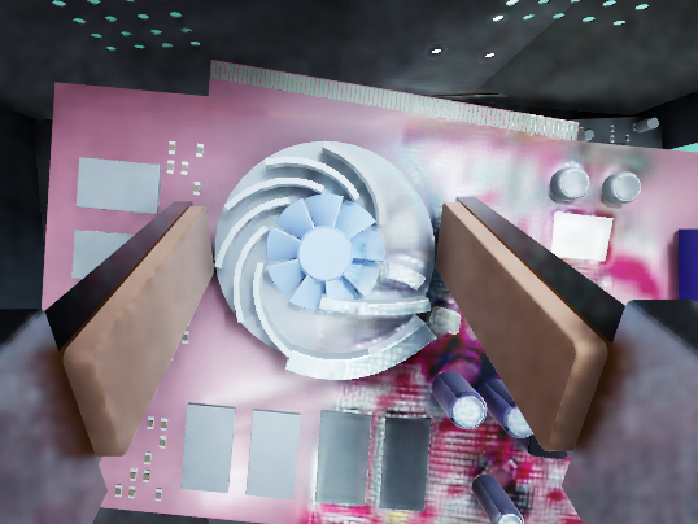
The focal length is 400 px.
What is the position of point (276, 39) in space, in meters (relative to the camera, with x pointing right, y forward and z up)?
(-0.022, 0.117, 0.067)

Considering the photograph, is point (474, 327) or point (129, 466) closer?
point (474, 327)

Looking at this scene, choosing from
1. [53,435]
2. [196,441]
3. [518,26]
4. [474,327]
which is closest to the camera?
[53,435]

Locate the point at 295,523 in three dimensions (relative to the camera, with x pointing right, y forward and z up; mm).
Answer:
(-13, 95, -60)

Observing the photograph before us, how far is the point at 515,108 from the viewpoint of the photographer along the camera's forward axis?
0.184 m

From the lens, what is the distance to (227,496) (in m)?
0.093

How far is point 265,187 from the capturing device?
76mm

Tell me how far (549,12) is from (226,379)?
129 mm

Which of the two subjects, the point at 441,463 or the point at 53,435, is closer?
the point at 53,435

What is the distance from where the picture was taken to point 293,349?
0.262 feet

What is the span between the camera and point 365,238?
8.1 centimetres

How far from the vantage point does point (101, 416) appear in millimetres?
41

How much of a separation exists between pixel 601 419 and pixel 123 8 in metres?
0.123

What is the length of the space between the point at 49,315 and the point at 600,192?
0.105 m

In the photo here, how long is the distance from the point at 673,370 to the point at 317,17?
11.0 centimetres

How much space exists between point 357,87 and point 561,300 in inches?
2.43

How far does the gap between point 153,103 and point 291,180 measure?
3.8cm

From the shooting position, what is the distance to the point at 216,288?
0.089m

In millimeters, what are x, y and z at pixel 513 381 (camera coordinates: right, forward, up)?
(21, 56, -16)

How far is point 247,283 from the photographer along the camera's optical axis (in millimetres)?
82

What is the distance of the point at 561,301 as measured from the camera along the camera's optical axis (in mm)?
49

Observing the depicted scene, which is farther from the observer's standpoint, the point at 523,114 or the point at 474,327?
the point at 523,114

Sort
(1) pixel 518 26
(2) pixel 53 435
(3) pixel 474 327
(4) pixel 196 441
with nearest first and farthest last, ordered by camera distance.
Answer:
(2) pixel 53 435
(3) pixel 474 327
(4) pixel 196 441
(1) pixel 518 26
